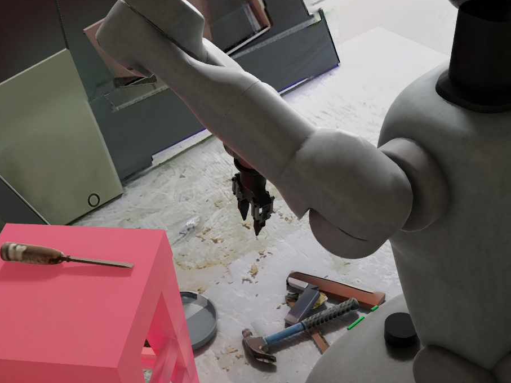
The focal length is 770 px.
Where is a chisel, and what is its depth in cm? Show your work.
Location: (54, 255)
Opposite edges: (0, 250), (133, 265)
Size in pixels = √((133 - 0)² + (265 - 250)²) = 134 px
Physical size ≈ 23.0 cm
Depth = focal length · physical size / size in pixels = 770 · 23.0 / 134 = 132.2 cm
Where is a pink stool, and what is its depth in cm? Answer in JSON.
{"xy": [55, 344], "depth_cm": 117.9}
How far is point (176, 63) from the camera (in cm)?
92.3
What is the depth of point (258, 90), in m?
0.919
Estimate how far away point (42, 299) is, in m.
1.257
